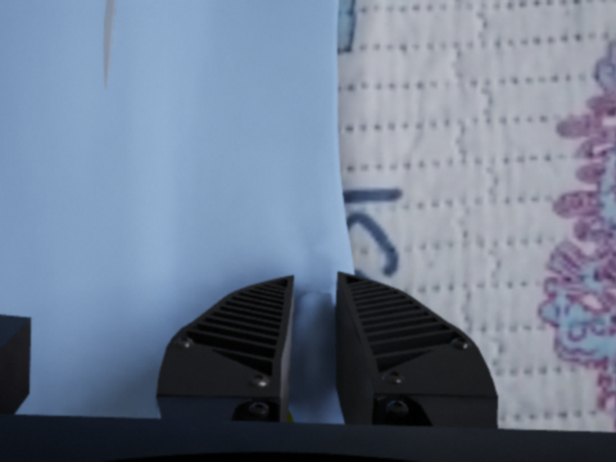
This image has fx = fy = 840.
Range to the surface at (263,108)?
~242 mm
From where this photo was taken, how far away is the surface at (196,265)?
~227 mm
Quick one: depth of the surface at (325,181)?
~234 mm
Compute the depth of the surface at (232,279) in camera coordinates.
~224 mm
